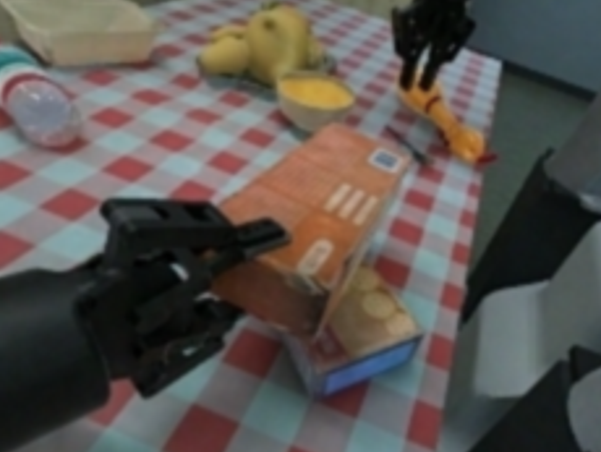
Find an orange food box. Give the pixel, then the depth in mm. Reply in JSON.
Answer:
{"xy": [317, 207], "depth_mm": 315}

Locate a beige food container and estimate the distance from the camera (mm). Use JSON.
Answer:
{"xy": [61, 35], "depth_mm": 677}

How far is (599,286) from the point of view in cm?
47.8

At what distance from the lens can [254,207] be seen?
0.30m

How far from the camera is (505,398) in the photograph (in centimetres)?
54.1

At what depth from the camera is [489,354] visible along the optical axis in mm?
620

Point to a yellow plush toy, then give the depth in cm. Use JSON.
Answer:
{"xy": [286, 37], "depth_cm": 73.7}

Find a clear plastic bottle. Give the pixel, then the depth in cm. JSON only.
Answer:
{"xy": [6, 61], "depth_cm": 56.7}

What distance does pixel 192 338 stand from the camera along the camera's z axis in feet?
0.84

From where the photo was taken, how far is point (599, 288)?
47.5 cm

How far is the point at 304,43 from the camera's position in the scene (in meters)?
0.77

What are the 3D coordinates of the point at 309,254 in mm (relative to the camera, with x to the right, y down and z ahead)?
(11, 25, 271)

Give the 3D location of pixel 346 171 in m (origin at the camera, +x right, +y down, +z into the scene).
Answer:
(0.046, -0.036, 0.367)

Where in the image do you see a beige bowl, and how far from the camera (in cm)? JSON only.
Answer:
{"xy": [304, 116], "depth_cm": 63.7}

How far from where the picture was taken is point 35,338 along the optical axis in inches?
7.23

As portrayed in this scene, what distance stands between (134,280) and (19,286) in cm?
4.3
